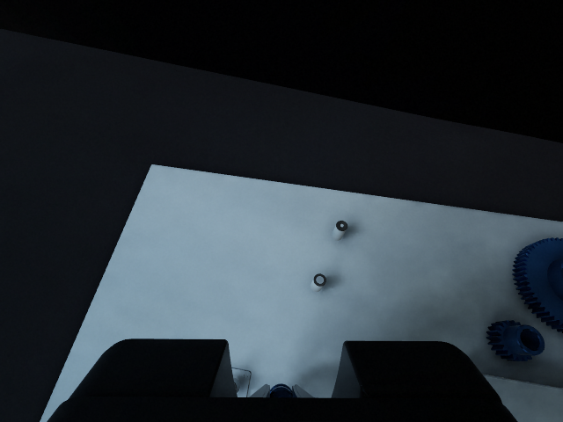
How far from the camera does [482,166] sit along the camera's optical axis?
24.2cm

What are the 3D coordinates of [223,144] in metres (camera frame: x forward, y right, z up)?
(0.250, -0.050, 0.058)

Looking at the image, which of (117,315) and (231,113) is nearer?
(117,315)

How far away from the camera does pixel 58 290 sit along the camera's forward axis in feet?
0.639

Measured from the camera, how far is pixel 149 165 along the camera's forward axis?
0.240 metres

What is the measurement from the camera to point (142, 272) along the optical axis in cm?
19.4

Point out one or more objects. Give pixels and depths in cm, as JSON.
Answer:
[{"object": "small blue gear", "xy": [506, 340], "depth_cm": 16.6}]

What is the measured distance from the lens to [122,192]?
0.749ft

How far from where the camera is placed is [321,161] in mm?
243

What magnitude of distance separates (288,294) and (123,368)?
15.2 cm

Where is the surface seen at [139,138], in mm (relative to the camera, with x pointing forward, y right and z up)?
(253, -125, 64)

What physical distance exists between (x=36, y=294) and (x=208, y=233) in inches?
4.74

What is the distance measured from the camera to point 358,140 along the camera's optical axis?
25.3cm

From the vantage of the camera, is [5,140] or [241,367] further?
[5,140]

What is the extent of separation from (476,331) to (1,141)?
0.397 meters

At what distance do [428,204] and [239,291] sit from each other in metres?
0.154

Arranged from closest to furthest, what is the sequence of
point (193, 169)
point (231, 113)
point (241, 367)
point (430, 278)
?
point (241, 367) < point (430, 278) < point (193, 169) < point (231, 113)

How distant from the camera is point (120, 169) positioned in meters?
0.238
